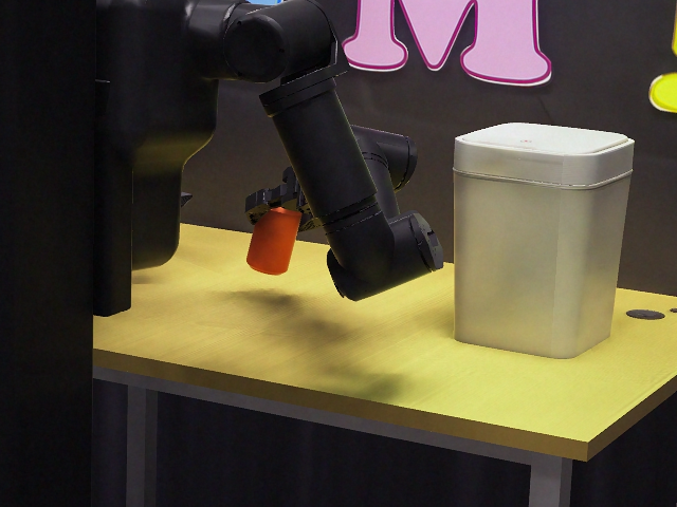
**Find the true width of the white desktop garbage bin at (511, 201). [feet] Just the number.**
0.8

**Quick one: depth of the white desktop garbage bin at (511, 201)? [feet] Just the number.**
8.3

